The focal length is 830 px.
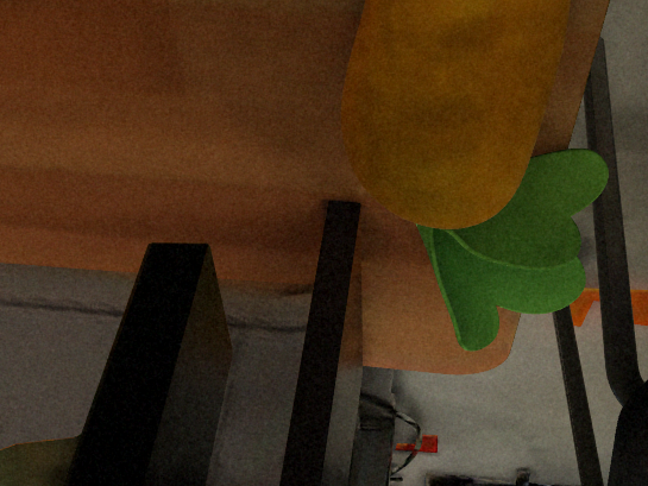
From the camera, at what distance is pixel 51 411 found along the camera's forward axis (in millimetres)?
243

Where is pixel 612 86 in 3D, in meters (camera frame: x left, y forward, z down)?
(-0.330, 0.914, -0.180)

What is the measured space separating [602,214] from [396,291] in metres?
0.486

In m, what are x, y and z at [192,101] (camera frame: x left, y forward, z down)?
(0.031, 0.195, -0.033)

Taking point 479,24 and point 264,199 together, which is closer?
point 479,24

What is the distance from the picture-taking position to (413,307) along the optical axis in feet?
0.844

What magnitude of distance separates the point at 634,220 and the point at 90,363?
3.251 ft

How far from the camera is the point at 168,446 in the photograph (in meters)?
0.085

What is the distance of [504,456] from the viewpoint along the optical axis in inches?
72.88

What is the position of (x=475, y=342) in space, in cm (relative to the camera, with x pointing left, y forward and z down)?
(-3.8, 20.8, 2.5)

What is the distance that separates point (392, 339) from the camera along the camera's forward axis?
10.86 inches

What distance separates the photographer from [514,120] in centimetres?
13.6

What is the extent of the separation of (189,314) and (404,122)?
0.059 metres

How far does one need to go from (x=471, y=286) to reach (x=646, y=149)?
0.872m

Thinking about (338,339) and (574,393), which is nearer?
(338,339)

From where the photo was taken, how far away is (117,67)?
19.0 cm

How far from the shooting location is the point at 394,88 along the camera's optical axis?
0.134 metres

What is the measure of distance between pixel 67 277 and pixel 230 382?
0.063 metres

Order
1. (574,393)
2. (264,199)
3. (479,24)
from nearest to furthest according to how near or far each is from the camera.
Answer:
(479,24) → (264,199) → (574,393)

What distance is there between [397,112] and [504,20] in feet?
0.075

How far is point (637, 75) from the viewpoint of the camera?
0.896m

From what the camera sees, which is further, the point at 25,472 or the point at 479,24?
the point at 479,24

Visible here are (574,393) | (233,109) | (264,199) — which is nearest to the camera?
(233,109)
